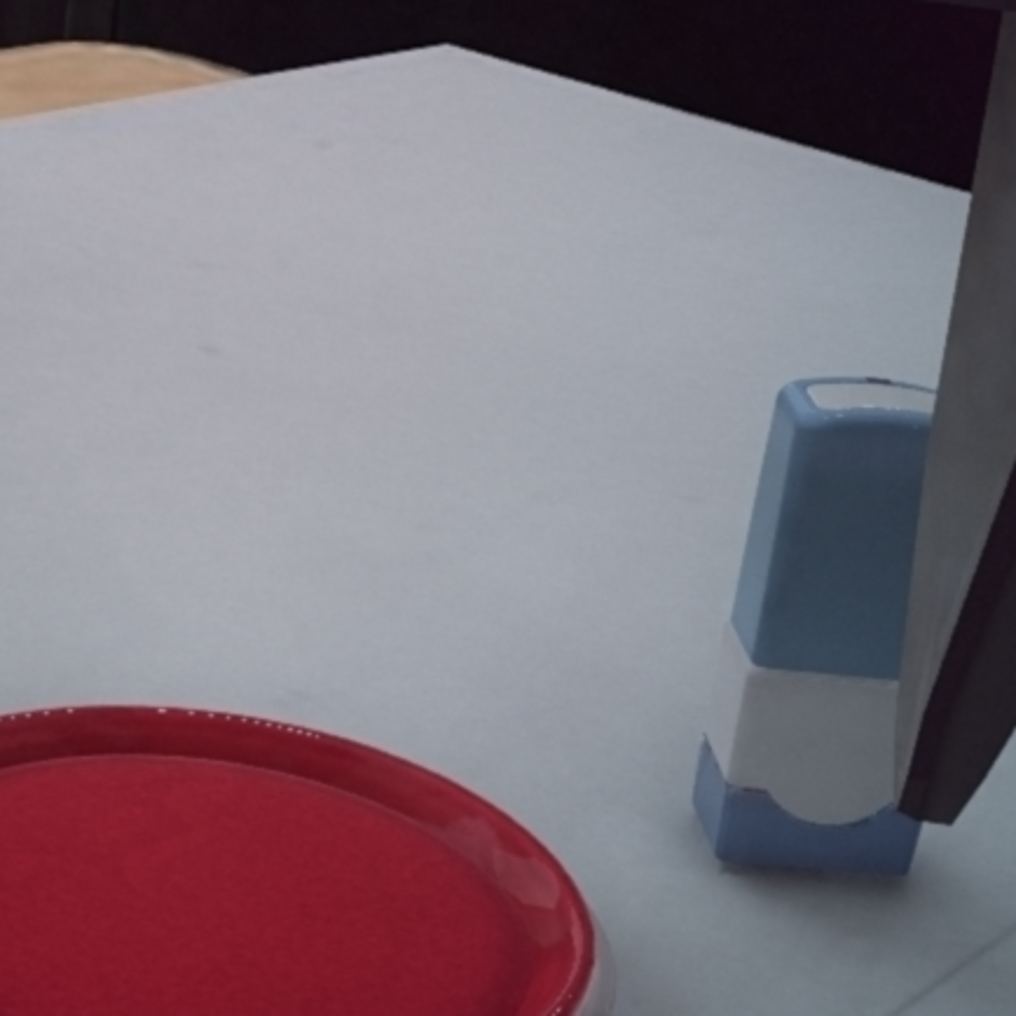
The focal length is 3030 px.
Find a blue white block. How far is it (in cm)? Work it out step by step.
Location: (729, 825)
Edge pixels: (693, 790), (910, 867)
Span in the image = √((910 - 693)² + (867 - 790)²) = 230 px
Real span ≈ 2.6 cm
Depth = focal length × real span / span in the image = 3030 × 2.6 / 230 = 34.3 cm
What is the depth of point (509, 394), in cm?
49.4
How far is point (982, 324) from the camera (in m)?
0.23
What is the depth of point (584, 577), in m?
0.42
